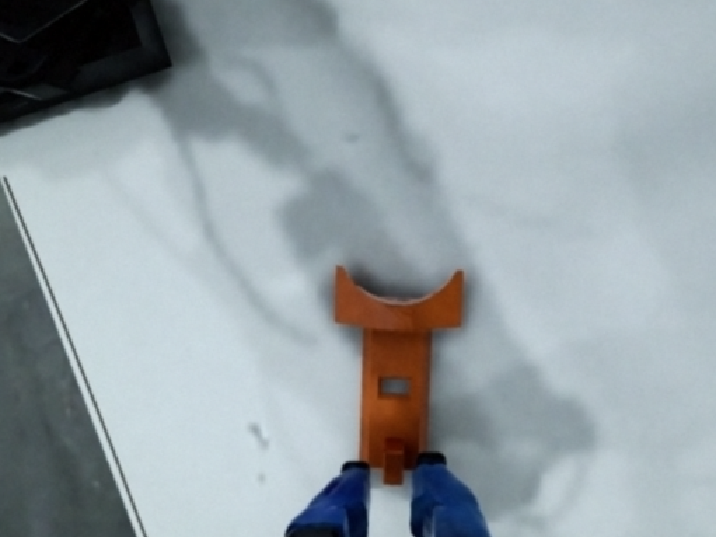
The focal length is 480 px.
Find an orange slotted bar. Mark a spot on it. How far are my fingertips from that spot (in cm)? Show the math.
Where the fingertips would meet: at (400, 481), depth ~ 17.3 cm
Orange slotted bar: at (402, 340), depth ~ 19.8 cm
Ahead = object depth - fingertip depth = 19.8 - 17.3 = 2.5 cm
Right of the fingertips ~ 0.1 cm
Down from the fingertips ~ -4.6 cm
Total distance = sqrt(ahead**2 + right**2 + down**2) = sqrt(2.5**2 + 0.1**2 + (-4.6)**2) = 5.2 cm
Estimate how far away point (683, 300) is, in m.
0.203
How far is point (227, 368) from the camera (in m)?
0.205
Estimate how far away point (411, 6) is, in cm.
19.6
